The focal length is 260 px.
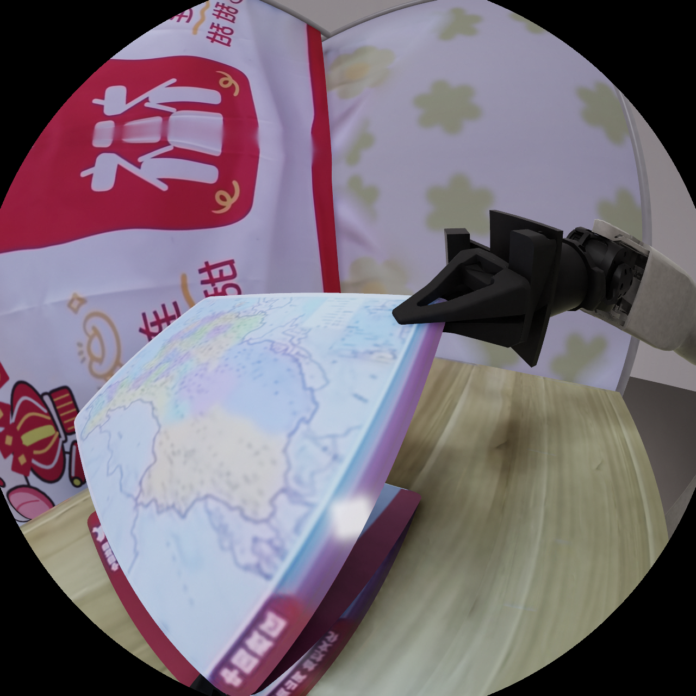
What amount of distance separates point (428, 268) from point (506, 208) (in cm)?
19.1

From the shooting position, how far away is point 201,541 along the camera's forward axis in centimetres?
6.5

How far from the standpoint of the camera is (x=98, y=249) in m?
0.195

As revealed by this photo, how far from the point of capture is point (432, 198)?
1.333 feet

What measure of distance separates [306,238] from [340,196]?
6.66 inches

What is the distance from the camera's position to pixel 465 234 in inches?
8.01

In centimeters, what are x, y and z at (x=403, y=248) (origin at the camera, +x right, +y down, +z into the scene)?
(11.0, -19.6, 47.7)

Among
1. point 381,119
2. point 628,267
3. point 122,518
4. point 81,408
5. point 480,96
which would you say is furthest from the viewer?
point 381,119

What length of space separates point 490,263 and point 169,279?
0.370 metres

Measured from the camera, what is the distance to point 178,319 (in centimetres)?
25.1

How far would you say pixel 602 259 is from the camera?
0.134 metres

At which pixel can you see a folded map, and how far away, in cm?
(231, 420), 11.3 cm

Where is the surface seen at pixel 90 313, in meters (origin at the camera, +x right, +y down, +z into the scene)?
(-0.314, -0.042, 0.201)

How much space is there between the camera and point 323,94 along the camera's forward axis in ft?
1.279

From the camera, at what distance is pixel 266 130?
1.102 ft

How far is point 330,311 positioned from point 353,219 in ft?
1.407

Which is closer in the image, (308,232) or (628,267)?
(628,267)

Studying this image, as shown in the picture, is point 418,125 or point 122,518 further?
point 418,125
